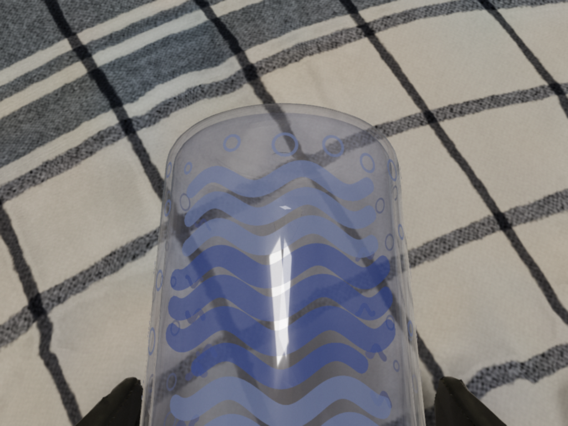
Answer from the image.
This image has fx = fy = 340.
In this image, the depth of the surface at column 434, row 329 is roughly 0.13 m.
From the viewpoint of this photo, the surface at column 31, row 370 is 0.13 m away.
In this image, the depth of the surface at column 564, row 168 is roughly 0.15 m.
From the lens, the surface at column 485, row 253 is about 0.14 m away.
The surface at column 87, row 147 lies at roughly 0.15 m from the camera.
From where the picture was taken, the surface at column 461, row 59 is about 0.16 m away.
